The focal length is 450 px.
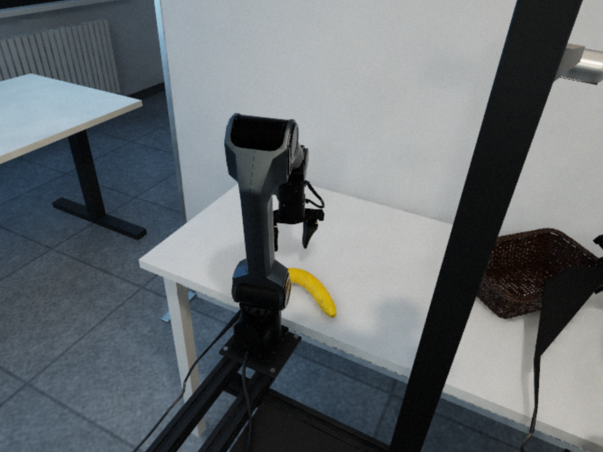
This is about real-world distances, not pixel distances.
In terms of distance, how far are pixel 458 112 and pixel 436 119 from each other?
59 millimetres

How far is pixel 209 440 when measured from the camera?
2.382 feet

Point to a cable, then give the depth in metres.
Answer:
[250,432], 0.756 metres

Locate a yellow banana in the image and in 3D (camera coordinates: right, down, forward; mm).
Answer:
(321, 290), at (42, 139, 977)

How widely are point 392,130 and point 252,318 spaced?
0.71m

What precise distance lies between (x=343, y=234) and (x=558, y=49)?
0.94 m

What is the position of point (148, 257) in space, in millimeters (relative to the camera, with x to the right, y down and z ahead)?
(-372, 78, 1095)

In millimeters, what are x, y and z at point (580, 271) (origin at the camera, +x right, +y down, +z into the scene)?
(537, 87, 879)

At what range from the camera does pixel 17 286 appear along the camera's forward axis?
205.8cm

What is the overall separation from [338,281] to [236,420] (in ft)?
1.34

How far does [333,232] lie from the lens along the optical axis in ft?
4.00

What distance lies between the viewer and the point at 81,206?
257.8cm

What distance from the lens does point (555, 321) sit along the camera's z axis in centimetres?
81.6

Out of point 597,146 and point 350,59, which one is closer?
point 597,146

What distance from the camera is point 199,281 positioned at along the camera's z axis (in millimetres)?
1032

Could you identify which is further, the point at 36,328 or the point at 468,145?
the point at 36,328

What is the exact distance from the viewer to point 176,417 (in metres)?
0.76

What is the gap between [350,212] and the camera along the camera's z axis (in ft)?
4.29

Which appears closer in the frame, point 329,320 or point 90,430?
point 329,320
